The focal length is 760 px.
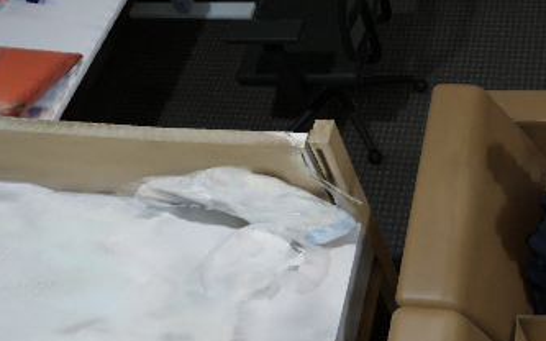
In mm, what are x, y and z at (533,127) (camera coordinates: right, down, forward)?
(681, -111, 1920)

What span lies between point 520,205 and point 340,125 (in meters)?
1.25

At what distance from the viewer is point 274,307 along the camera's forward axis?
1.89 m

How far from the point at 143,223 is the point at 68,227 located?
22.3 centimetres

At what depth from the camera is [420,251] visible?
1632 millimetres

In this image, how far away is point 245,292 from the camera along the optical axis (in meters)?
1.91

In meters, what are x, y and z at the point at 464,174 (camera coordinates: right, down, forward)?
(0.436, 0.011, 1.701)

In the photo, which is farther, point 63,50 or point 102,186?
point 63,50

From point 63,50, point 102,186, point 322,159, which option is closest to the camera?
point 322,159

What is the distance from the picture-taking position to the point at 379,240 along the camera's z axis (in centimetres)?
209.7

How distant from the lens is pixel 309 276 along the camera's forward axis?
1865 millimetres

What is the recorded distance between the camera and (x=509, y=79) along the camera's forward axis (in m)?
2.85

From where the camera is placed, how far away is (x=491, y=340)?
165.6 centimetres

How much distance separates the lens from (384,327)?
8.131 ft

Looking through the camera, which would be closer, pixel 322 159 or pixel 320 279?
pixel 322 159

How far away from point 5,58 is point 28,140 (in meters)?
0.61

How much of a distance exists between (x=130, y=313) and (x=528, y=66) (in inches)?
69.29

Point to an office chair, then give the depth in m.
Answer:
(332, 13), 2.665 m
